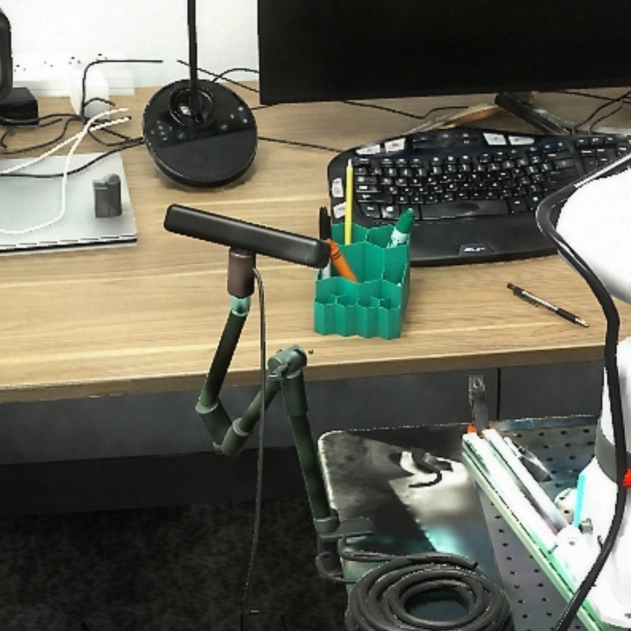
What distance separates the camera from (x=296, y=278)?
3.761 metres

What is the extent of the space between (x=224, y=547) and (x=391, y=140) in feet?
2.829

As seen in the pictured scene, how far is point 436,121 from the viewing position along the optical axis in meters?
4.090

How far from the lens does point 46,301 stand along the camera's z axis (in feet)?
12.202

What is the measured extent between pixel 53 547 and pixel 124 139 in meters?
0.762

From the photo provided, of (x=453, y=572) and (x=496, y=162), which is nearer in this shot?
(x=453, y=572)

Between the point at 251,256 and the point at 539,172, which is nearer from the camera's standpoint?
the point at 251,256

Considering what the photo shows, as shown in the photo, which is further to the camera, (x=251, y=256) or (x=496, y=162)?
(x=496, y=162)

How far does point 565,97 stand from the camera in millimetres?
4173

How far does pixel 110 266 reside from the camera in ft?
12.435

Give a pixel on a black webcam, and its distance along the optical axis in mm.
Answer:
[223, 120], 3975 mm

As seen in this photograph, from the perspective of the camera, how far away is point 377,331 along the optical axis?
143.31 inches

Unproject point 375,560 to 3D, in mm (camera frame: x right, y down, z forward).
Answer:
(63, 257, 3199)

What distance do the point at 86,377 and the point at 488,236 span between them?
1.839 feet

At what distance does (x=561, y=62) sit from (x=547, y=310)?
16.82 inches

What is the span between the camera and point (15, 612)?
441.3 cm

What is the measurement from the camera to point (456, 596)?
3194mm

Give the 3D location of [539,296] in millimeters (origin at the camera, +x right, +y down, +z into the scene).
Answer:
(274, -23, 3722)
